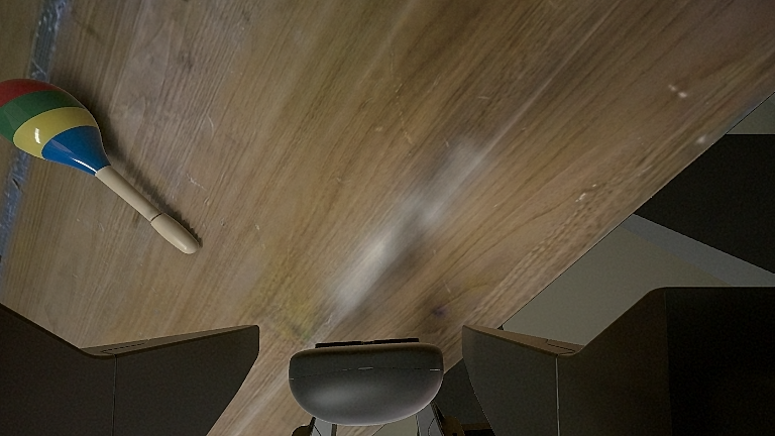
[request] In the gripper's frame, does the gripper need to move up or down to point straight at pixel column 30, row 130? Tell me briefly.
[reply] Move up.
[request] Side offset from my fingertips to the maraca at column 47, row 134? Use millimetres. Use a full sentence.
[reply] The side-to-side move that centers the gripper on the maraca at column 47, row 134 is 260 millimetres left.
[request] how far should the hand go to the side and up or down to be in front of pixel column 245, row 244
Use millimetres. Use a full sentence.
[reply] Before approaching pixel column 245, row 244, the arm must first move 127 millimetres left and 28 millimetres up.
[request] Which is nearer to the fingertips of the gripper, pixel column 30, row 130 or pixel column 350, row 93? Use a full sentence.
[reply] Given pixel column 30, row 130 and pixel column 350, row 93, the closer one to the gripper is pixel column 350, row 93.
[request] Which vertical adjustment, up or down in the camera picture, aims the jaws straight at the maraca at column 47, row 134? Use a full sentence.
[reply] In the camera picture, the vertical way to aim at the maraca at column 47, row 134 is up.
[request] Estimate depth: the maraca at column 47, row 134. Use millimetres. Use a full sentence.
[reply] In camera coordinates, the maraca at column 47, row 134 has a depth of 236 millimetres.
